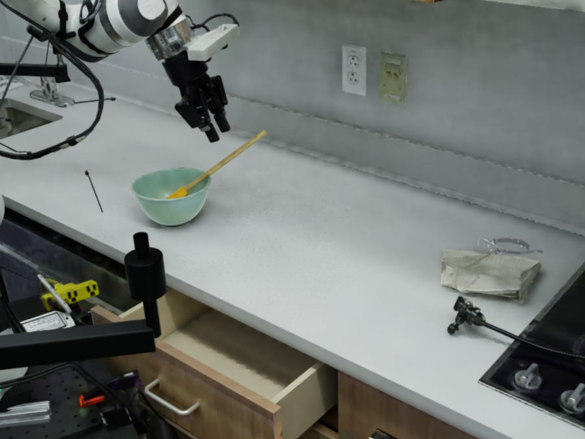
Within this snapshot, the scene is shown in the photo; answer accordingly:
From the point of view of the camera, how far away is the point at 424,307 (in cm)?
129.6

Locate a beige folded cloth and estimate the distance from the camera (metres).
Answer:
(465, 268), 1.365 metres

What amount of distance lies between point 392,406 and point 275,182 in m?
0.73

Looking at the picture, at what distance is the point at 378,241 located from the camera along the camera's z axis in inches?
59.29

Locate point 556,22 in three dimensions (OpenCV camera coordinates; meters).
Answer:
(0.496, -0.371, 1.401)

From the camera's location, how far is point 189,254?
1.48 metres

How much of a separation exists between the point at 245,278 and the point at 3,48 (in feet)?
5.87

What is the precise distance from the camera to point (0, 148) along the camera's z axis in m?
2.02

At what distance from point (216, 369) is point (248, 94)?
858 millimetres

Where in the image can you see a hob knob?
(583, 404)

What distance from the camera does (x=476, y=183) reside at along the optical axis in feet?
5.35

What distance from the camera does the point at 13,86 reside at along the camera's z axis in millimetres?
2501

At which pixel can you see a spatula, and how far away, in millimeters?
(179, 192), 1589 millimeters

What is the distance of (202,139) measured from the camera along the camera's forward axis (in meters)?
2.03

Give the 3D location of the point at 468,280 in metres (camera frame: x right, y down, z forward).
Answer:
(0.315, 0.109, 1.338)

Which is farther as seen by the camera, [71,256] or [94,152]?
[94,152]

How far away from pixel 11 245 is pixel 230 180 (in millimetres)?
556

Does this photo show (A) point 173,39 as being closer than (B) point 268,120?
Yes

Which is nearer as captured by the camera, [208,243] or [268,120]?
[208,243]

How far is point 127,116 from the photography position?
220.8 centimetres
